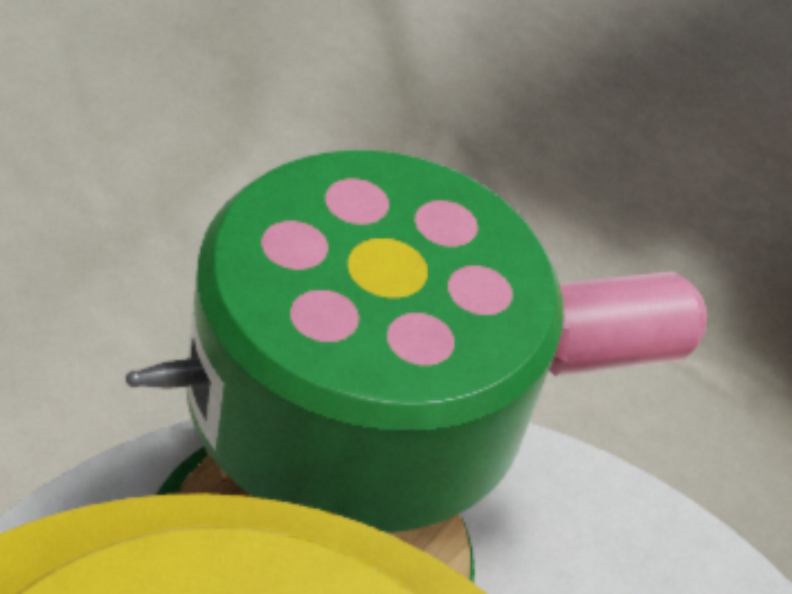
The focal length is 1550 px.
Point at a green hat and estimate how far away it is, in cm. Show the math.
Location: (410, 361)
Opposite edges: (196, 289), (544, 383)
Apparent size = sqrt((544 - 196)^2 + (383 - 289)^2) = 360 px
True size: about 4.8 cm
Distance from the camera = focal length * true size / apparent size = 1550 * 4.8 / 360 = 20.7 cm
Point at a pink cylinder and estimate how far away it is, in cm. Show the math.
Location: (660, 307)
Opposite edges: (620, 276), (630, 366)
Apparent size = sqrt((630 - 620)^2 + (366 - 276)^2) = 91 px
True size: about 1.4 cm
Distance from the camera = focal length * true size / apparent size = 1550 * 1.4 / 91 = 23.8 cm
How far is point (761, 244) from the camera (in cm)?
47.0
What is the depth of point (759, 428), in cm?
42.0
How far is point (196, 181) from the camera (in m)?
0.437
